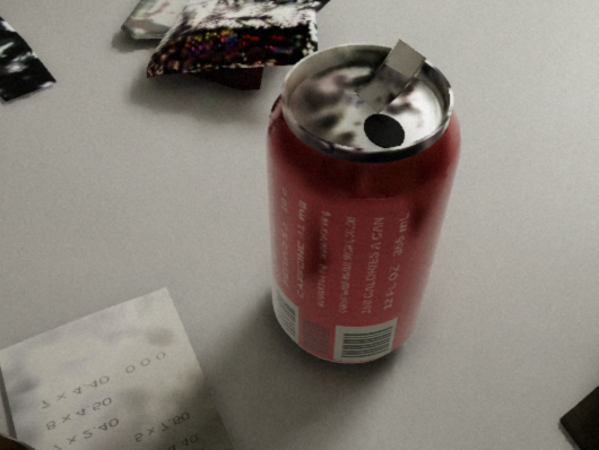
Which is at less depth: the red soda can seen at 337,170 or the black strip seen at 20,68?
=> The red soda can.
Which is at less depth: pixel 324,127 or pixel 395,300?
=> Pixel 324,127.
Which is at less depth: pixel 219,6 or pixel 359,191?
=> Pixel 359,191.
